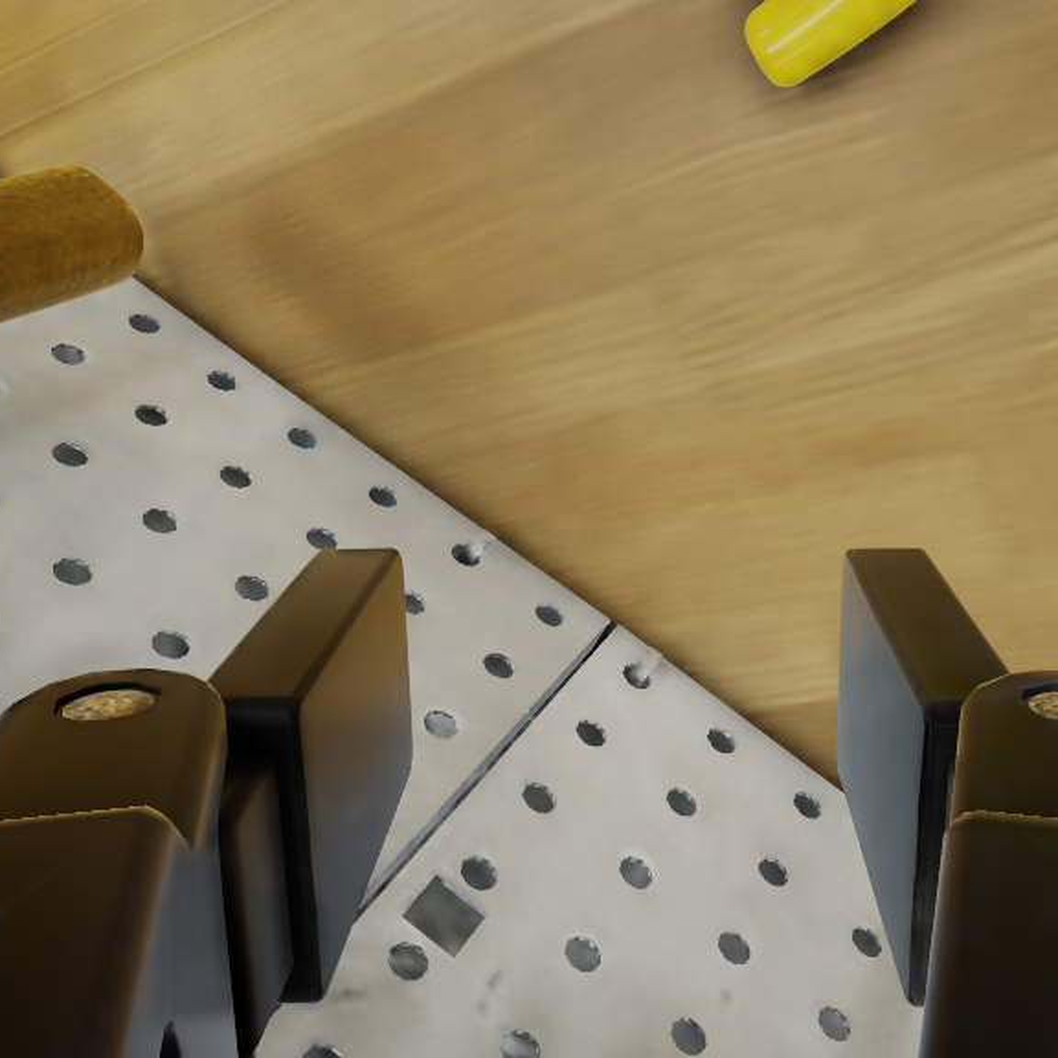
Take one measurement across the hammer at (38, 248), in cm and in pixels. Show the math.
Physical size ≈ 2.8 cm
Edge pixels: (15, 176), (56, 304)
Size in the image = √((56 - 15)² + (304 - 176)²) = 134 px
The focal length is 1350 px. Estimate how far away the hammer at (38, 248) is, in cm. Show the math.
Depth = focal length × physical size / size in the image = 1350 × 2.8 / 134 = 28.2 cm
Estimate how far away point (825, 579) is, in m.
0.31
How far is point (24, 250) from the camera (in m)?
0.27
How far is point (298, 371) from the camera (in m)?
0.35
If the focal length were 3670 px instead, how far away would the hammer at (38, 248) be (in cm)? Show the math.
Depth = focal length × physical size / size in the image = 3670 × 2.8 / 134 = 76.7 cm
